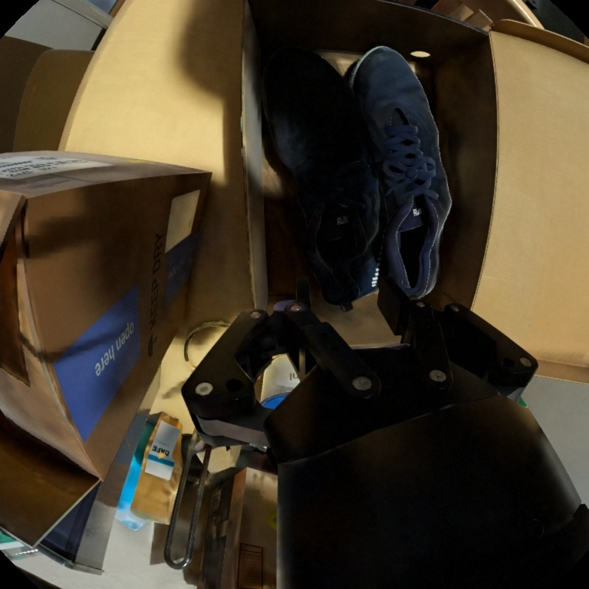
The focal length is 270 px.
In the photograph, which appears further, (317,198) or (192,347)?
(192,347)

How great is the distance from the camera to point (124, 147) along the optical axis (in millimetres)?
267

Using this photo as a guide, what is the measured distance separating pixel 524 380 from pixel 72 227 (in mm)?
201

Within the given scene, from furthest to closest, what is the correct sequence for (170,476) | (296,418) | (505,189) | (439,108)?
1. (170,476)
2. (439,108)
3. (505,189)
4. (296,418)

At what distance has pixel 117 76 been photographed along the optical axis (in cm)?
21.9

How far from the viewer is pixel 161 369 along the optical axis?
16.75 inches

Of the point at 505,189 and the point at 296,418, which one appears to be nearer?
the point at 296,418

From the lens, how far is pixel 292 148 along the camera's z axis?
231 millimetres

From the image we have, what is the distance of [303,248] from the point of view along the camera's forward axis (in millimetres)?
262

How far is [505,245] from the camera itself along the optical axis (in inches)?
7.73

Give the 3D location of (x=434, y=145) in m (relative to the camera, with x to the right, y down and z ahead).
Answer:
(0.149, -0.159, 0.228)

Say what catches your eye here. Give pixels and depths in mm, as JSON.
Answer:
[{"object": "navy shoe", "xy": [404, 150], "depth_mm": 215}, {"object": "brown bag", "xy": [148, 501], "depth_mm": 303}]

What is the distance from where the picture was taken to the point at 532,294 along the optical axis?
0.198 metres

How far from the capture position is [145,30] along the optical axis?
0.191m

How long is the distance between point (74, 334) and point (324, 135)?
24.7 cm

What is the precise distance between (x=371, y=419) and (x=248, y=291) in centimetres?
30.8

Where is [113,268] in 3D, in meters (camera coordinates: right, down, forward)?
(-0.108, -0.016, 0.135)

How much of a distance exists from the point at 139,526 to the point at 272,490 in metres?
0.282
